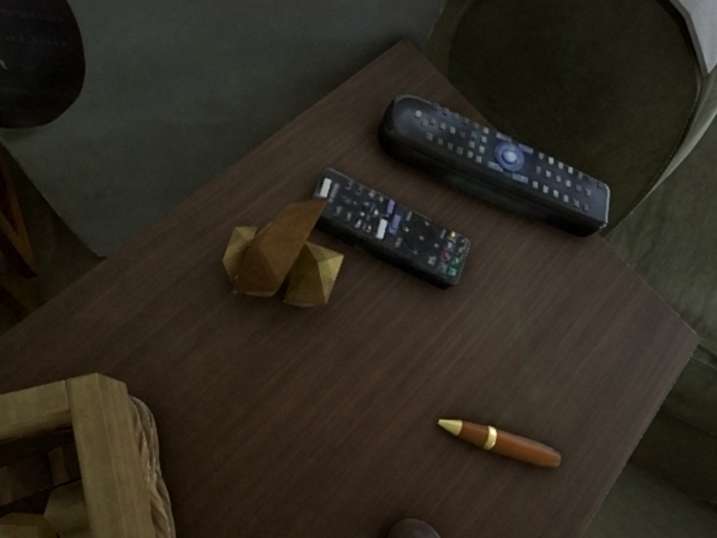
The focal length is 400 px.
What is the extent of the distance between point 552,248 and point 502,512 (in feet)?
0.753

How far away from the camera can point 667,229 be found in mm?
691

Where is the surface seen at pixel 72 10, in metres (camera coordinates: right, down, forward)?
(-0.240, -0.206, 0.327)

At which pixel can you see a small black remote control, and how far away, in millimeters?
[415, 253], 320 millimeters

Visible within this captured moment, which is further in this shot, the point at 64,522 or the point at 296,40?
the point at 296,40

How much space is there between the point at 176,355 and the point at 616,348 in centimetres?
36.9

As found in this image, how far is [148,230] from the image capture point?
10.67 inches

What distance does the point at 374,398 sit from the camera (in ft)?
0.937

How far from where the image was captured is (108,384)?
0.137 meters

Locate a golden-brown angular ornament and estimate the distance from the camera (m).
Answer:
(255, 261), 0.232 m

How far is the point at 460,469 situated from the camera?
0.949 feet

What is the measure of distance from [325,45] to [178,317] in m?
0.298

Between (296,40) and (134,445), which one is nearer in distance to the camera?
(134,445)

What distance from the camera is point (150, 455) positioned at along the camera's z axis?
0.608 ft

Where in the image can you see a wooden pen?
(510, 441)

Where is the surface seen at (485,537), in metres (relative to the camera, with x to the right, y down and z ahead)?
(0.088, 0.199, 0.278)

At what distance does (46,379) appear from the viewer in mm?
212

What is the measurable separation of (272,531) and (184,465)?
0.238ft

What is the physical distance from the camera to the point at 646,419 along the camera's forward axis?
36.5cm

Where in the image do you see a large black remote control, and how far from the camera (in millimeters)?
[434,126], 363 millimeters

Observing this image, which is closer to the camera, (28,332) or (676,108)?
(28,332)
